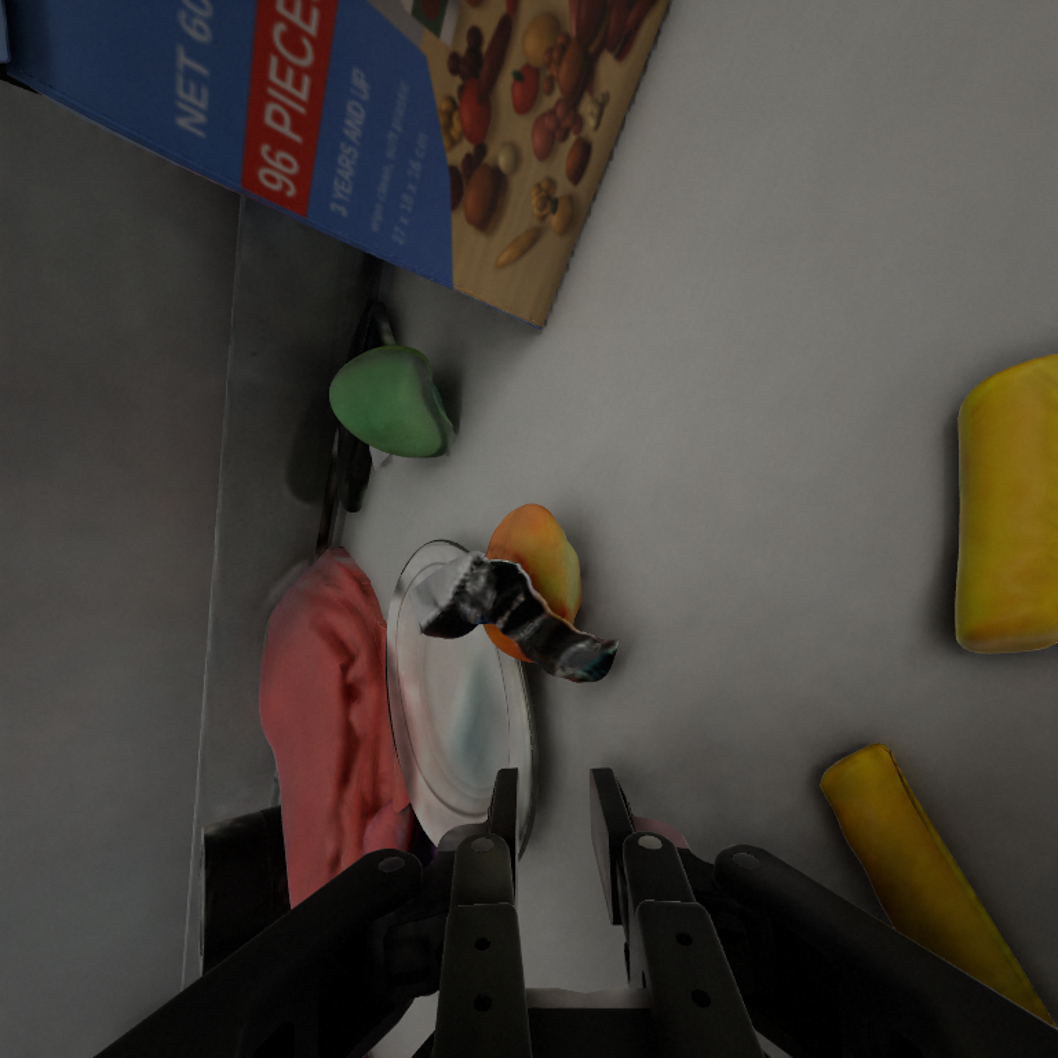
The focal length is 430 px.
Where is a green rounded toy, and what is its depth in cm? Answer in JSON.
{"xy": [402, 416], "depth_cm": 23.0}
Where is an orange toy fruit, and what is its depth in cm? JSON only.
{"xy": [535, 555], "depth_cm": 14.0}
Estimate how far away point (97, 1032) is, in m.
0.616
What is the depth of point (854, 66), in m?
0.106
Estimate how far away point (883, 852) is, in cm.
8.9
